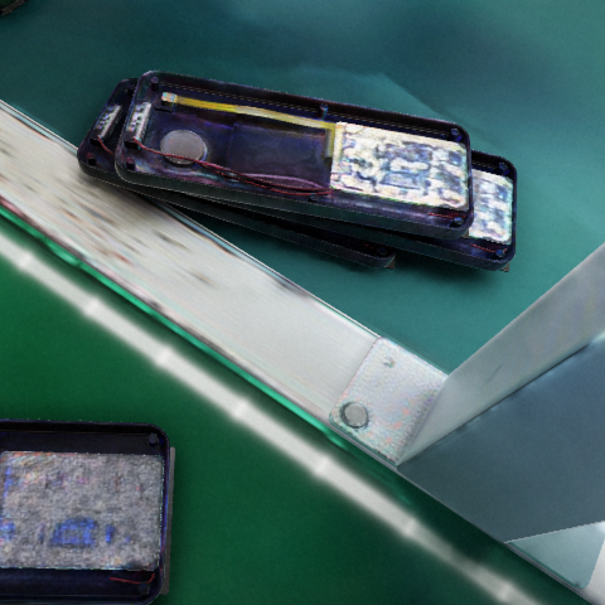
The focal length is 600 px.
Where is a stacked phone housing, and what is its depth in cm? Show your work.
Position in the image: (289, 172)
Endpoints: (125, 122), (472, 184)
Size in pixels = sqrt((472 - 125)^2 + (184 - 122)^2) = 352 px
Real size ≈ 13.6 cm
Depth = focal length * real size / size in pixels = 600 * 13.6 / 352 = 23.2 cm
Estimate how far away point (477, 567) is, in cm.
19.6
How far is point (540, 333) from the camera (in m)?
0.143
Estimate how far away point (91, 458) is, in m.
0.195
